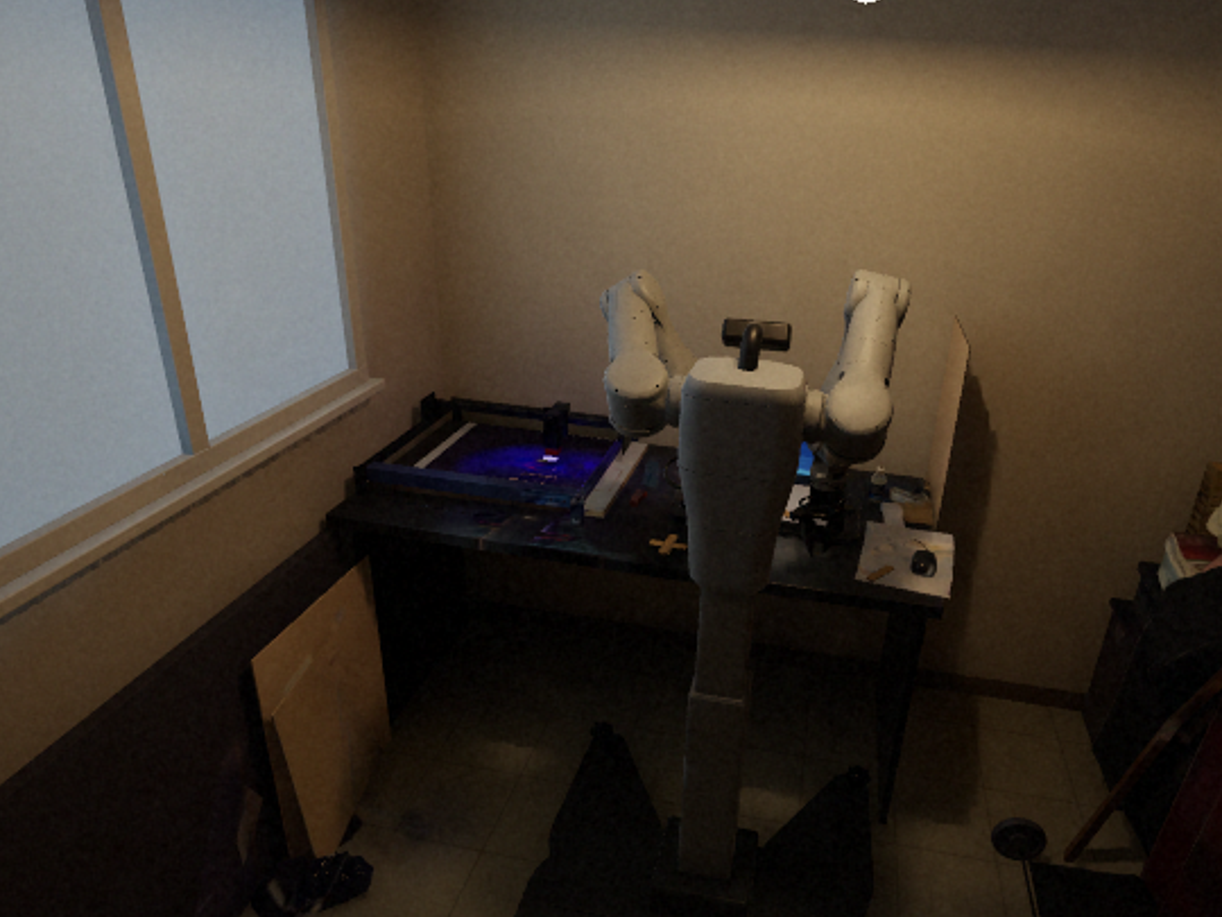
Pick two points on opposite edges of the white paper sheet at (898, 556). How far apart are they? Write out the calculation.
True size ≈ 20.9 cm
Endpoints: (862, 549), (952, 567)
Size in the image = sqrt((952 - 862)^2 + (567 - 549)^2) = 92 px
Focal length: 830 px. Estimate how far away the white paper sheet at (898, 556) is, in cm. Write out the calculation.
Depth = focal length * true size / size in the image = 830 * 20.9 / 92 = 188.6 cm
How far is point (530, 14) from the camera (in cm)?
211.5
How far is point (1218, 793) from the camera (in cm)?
175.7
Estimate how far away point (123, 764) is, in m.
1.457
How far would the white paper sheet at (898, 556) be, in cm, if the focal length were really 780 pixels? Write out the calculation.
Depth = focal length * true size / size in the image = 780 * 20.9 / 92 = 177.2 cm
